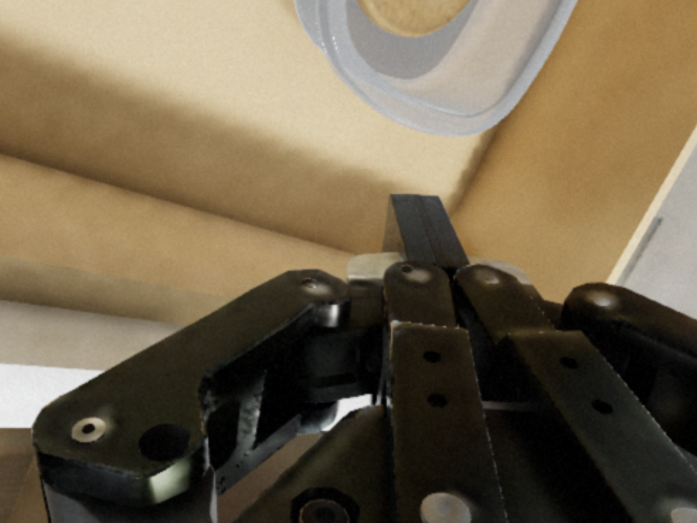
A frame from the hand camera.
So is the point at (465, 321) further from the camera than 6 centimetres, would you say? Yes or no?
Yes.
